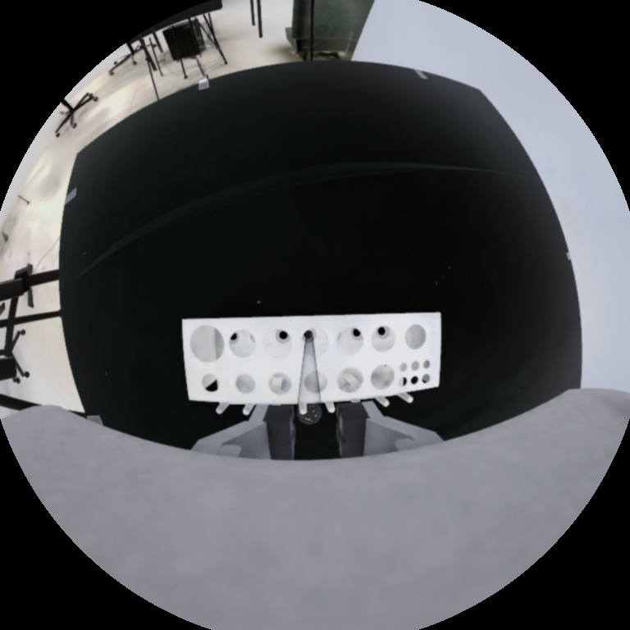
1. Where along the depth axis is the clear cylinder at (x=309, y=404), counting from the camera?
Approximately 6.2 cm
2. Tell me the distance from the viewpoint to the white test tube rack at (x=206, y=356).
Approximately 21.6 cm
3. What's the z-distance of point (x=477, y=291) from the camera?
Approximately 28.7 cm
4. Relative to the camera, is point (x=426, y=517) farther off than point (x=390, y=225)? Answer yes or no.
No
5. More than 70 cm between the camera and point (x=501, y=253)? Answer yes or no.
No
